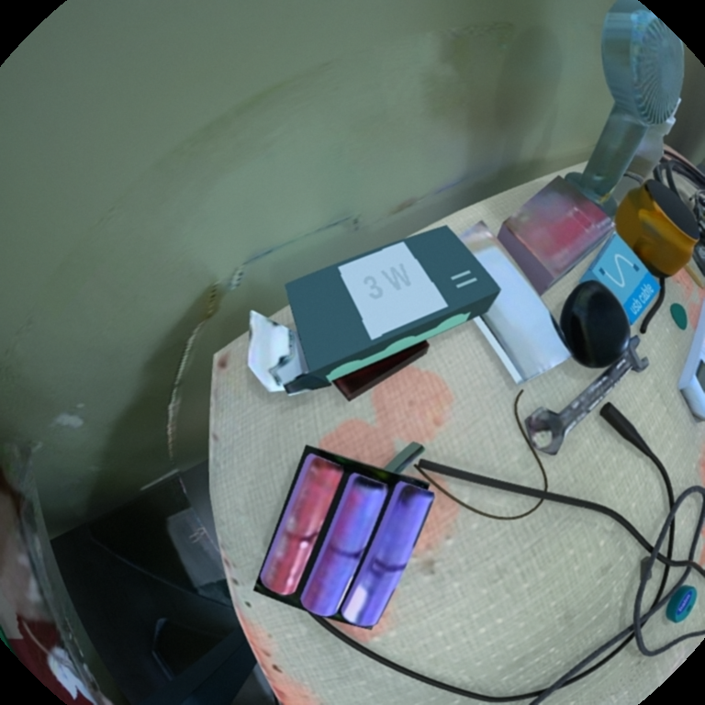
**how wide would u say the dark green box near x=358, y=321 is**
Around 5.6 centimetres

**Can you tell how far the battery pack near x=309, y=564 is from the camera?**
Around 11.3 centimetres

